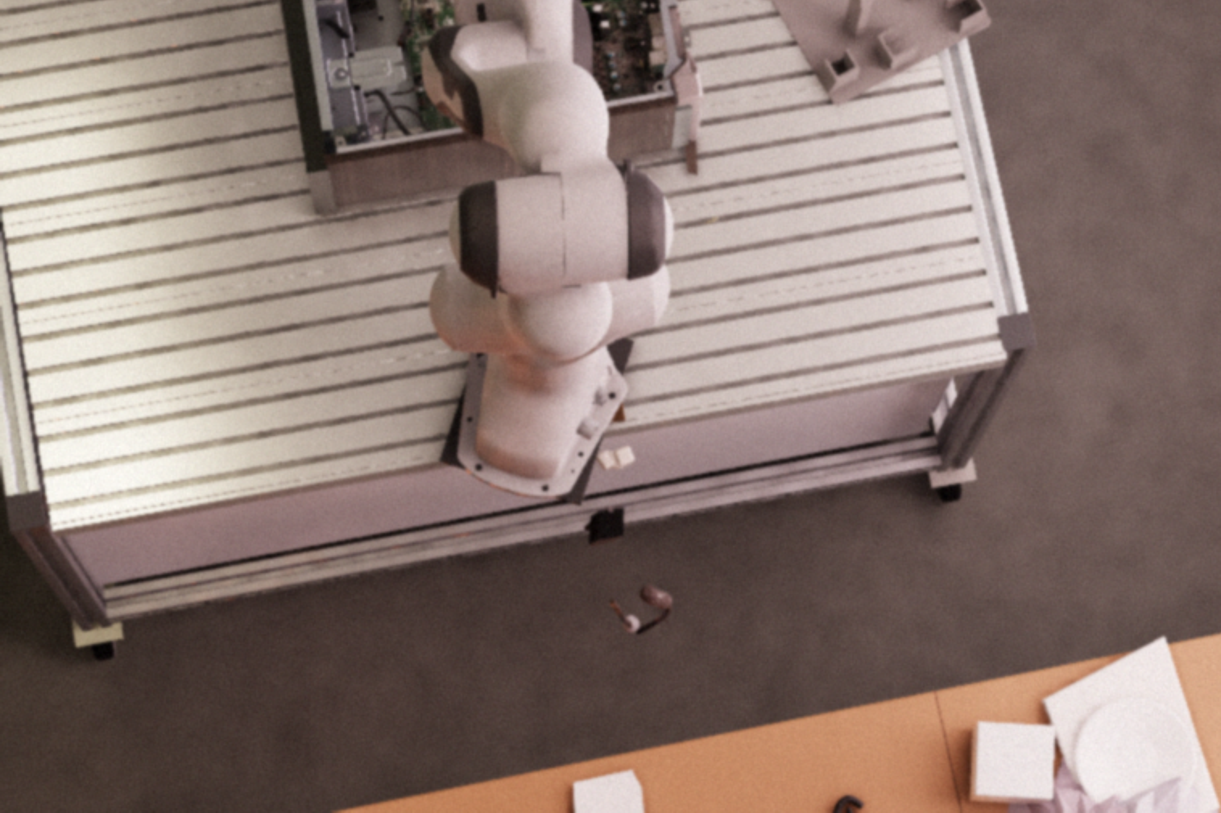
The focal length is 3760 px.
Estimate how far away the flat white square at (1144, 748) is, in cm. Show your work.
Real span ≈ 14.1 cm
Opposite edges: (1074, 753), (1194, 746)
Apparent span = √((1194 − 1074)² + (753 − 746)²) = 120 px
Depth = focal length × real span / apparent span = 3760 × 14.1 / 120 = 441.8 cm
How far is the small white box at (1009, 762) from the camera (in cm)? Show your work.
Real span ≈ 9.4 cm
Opposite edges: (971, 761), (1053, 764)
Apparent span = √((1053 − 971)² + (764 − 761)²) = 82 px
Depth = focal length × real span / apparent span = 3760 × 9.4 / 82 = 431.0 cm
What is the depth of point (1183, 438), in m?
5.256
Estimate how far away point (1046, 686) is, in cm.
440.5
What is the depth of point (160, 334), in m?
4.356
